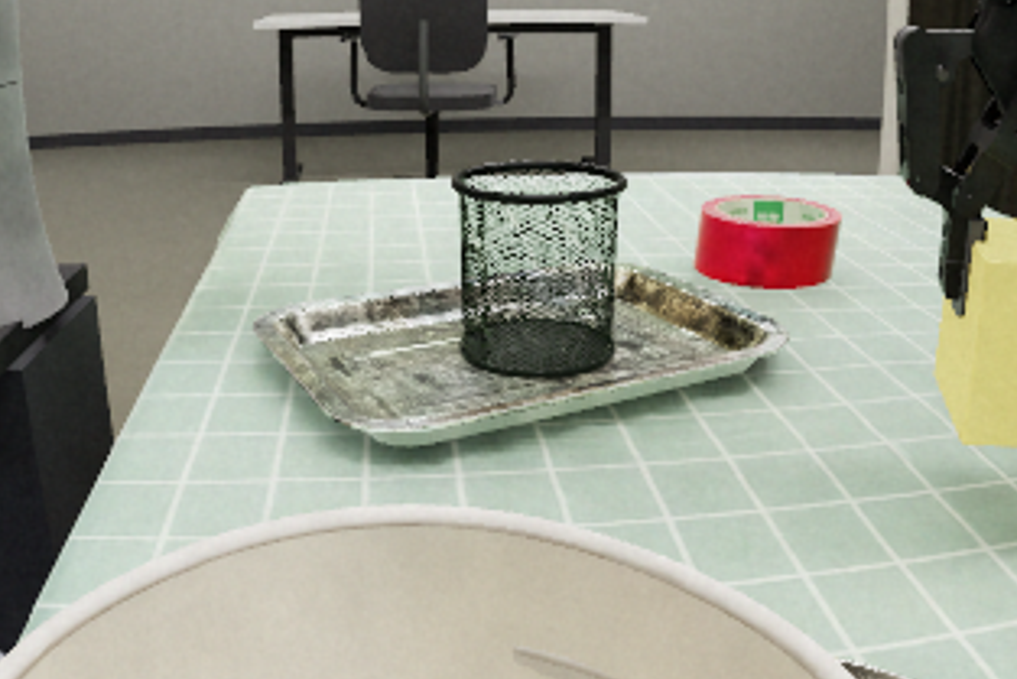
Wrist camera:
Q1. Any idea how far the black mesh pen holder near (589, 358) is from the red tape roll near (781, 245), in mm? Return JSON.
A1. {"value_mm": 197}

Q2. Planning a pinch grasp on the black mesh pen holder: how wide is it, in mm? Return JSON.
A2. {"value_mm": 77}

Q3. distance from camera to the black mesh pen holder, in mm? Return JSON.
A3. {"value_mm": 552}

